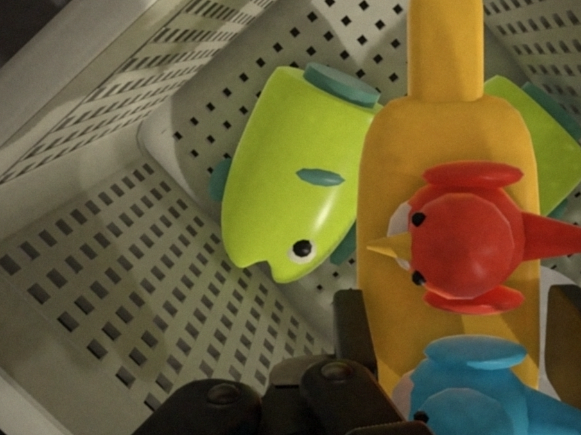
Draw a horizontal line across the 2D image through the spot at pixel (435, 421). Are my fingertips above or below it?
above
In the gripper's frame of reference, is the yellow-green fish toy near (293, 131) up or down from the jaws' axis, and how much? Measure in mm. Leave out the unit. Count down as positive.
-27
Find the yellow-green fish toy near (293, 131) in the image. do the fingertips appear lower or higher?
lower
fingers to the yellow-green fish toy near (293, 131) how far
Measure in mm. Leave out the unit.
102
